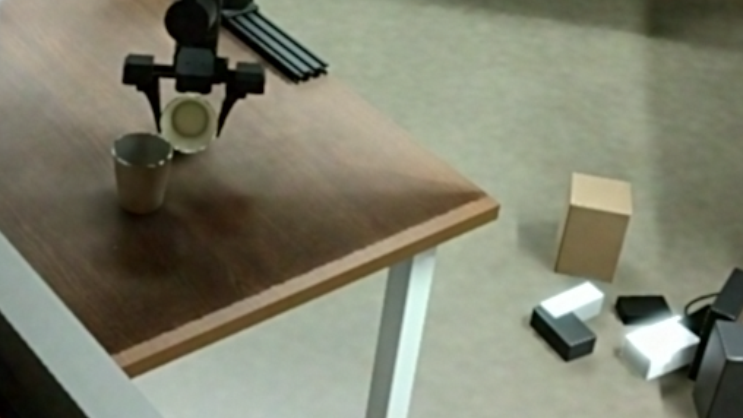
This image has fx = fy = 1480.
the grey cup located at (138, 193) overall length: 0.10 m
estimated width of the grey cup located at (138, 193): 0.07 m
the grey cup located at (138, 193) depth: 1.86 m
